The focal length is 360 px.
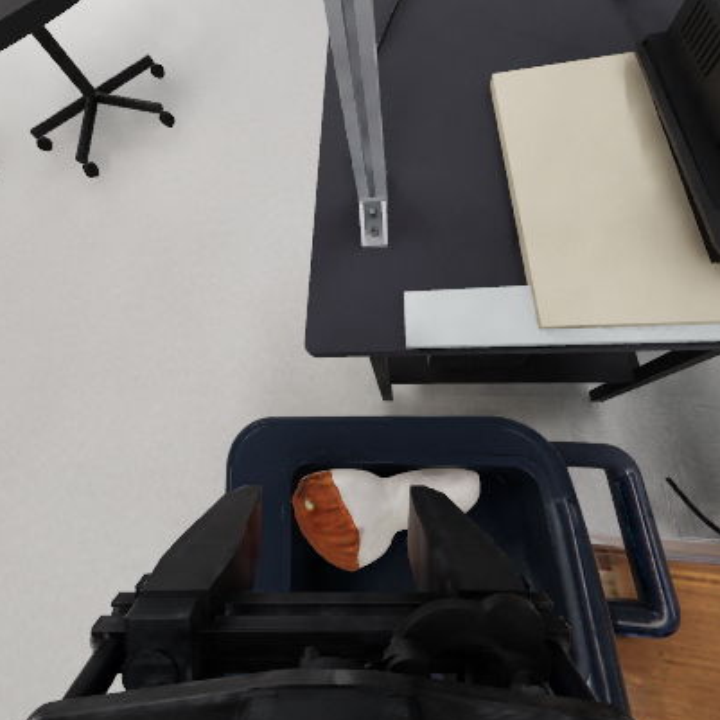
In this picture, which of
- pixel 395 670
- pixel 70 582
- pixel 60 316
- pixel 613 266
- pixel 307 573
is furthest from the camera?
pixel 60 316

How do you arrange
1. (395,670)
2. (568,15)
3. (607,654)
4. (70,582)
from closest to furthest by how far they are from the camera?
(395,670), (607,654), (568,15), (70,582)

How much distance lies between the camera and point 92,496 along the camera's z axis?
3.024 feet

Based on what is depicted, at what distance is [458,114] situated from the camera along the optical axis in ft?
0.965

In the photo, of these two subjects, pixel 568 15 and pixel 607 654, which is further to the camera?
pixel 568 15

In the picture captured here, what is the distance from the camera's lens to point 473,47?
0.317 meters

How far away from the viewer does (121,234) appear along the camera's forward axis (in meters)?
1.187

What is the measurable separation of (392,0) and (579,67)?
0.221m

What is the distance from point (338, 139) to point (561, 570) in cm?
33.1

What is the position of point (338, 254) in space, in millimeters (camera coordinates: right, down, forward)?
(-20, -84, 266)

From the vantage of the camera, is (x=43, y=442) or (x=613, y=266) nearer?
(x=613, y=266)

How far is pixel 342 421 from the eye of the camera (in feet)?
0.588

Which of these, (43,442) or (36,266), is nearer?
(43,442)

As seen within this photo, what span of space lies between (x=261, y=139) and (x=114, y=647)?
151.8 centimetres

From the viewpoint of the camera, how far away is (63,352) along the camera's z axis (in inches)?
41.91

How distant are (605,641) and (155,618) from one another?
154 millimetres

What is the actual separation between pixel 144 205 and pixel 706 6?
58.15 inches

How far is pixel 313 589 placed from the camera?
18.6 centimetres

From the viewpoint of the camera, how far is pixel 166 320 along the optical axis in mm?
1057

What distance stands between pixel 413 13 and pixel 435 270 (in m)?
0.309

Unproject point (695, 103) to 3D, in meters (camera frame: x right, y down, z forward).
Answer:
(0.214, -0.169, 0.235)

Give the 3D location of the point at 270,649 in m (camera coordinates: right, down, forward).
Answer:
(-0.021, 0.062, 0.083)

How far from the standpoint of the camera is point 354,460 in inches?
6.70
